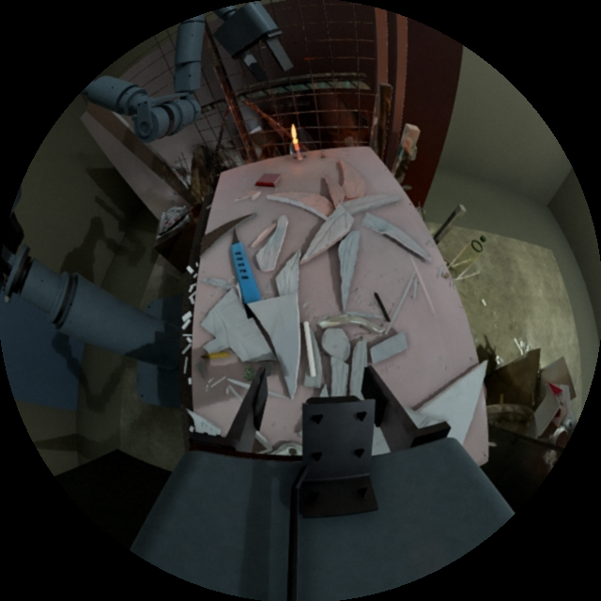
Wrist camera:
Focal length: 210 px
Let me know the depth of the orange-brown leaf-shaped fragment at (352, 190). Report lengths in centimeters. The orange-brown leaf-shaped fragment at (352, 190) sits about 40.5 cm away.
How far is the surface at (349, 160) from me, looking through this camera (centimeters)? Depth: 47.3 cm.
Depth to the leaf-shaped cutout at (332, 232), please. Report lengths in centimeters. Close to 35.0 cm.
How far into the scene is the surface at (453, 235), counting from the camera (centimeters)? I'd say 116.3 cm.
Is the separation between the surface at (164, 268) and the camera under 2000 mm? Yes
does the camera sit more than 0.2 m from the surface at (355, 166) Yes
